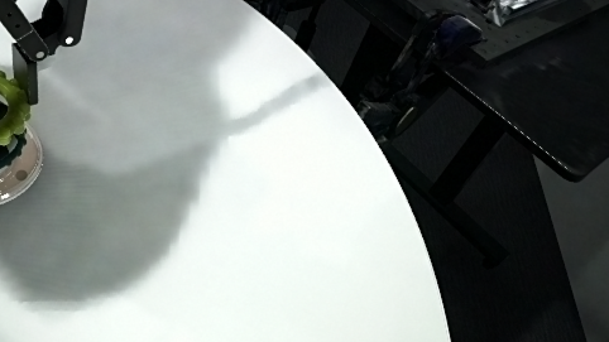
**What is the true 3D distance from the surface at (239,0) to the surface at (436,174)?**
They're about 66.1 inches apart.

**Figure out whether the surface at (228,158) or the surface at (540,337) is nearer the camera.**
the surface at (228,158)

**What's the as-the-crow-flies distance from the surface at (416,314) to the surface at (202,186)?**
approx 7.0 inches

